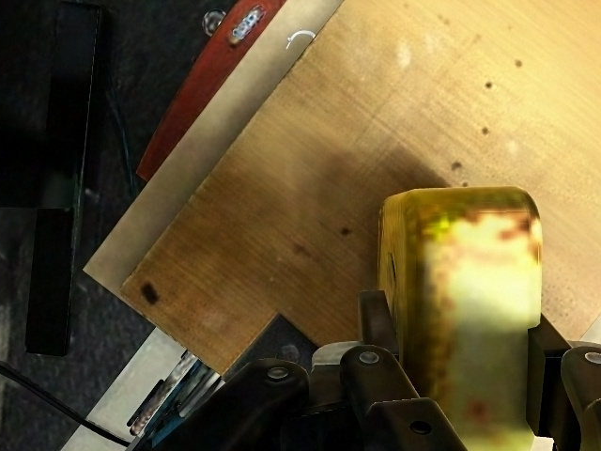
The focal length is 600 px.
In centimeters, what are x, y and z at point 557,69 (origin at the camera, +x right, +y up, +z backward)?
(8.9, 5.4, -20.7)

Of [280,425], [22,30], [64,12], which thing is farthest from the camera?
[22,30]

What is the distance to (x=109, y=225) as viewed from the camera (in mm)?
1154

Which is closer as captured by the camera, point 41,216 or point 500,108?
point 500,108

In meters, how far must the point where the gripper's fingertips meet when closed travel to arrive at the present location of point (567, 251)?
0.071

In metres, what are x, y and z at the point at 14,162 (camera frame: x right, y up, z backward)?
(-0.389, 0.086, -0.830)

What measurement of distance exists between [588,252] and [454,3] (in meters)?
0.099

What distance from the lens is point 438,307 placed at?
0.140m

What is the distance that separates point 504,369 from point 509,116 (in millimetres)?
102

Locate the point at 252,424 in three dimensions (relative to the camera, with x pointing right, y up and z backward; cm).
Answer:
(-0.8, -3.4, -10.2)

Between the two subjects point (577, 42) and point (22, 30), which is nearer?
point (577, 42)

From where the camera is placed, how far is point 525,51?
0.681 feet

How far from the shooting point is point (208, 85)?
26.6cm

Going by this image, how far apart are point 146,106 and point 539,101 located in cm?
102.7

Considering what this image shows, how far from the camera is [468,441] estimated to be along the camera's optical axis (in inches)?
5.60

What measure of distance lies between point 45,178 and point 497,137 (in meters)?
0.853

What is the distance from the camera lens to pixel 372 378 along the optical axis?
0.370 ft

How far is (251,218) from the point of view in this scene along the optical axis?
0.213m

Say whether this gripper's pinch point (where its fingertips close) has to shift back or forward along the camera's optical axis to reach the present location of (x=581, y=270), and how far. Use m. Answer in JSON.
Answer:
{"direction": "forward", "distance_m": 0.041}

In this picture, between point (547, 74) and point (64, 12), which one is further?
point (64, 12)

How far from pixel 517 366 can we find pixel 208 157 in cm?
14.0

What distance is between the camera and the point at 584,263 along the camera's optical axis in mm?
208

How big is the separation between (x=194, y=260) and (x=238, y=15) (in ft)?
0.384

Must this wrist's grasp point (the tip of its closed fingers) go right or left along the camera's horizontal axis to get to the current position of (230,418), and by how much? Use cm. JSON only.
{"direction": "left", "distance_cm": 5.0}

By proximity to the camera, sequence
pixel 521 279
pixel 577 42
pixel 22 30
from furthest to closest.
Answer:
pixel 22 30
pixel 577 42
pixel 521 279

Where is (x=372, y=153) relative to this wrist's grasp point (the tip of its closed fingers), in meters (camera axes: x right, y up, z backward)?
(-0.013, 0.052, -0.043)

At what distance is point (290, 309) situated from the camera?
0.213 metres
